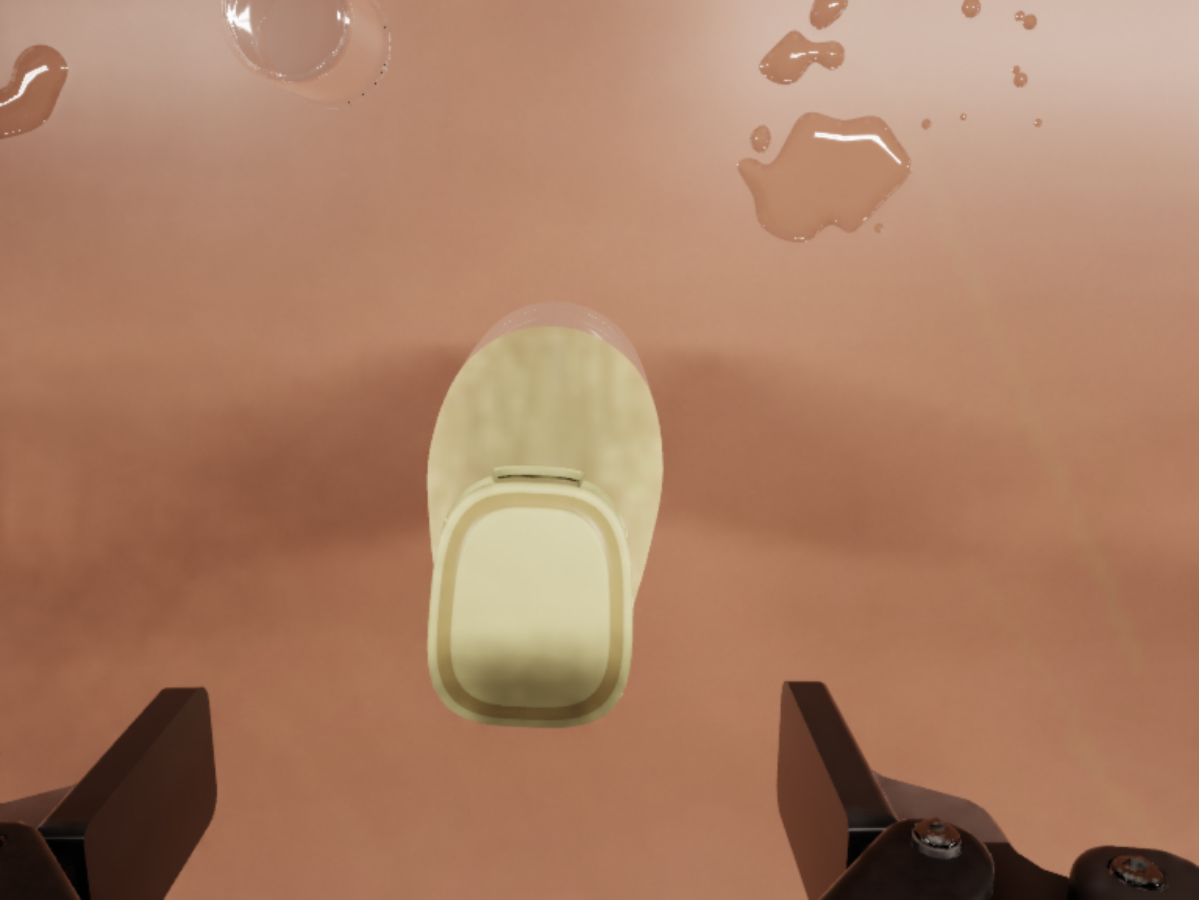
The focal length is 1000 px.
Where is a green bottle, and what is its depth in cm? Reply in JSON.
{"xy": [562, 436], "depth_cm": 21.7}
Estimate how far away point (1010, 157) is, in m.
0.394
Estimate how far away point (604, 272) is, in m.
0.402
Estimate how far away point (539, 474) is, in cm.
19.9
